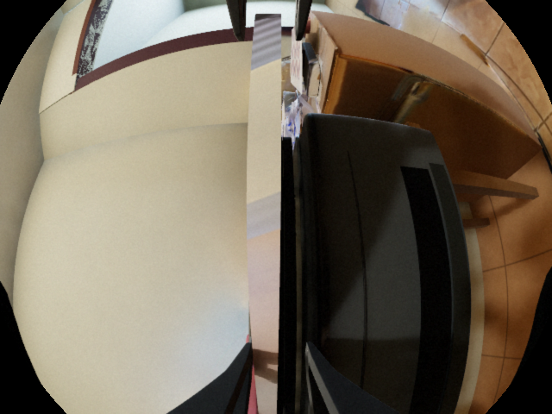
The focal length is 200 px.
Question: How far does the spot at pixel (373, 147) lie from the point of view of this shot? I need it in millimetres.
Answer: Around 164 mm.

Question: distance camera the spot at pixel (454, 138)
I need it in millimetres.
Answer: I'd estimate 325 mm.

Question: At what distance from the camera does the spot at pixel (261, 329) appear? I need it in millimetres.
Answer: Depth: 92 mm.

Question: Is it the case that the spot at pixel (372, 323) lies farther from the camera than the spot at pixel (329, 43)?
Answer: No.

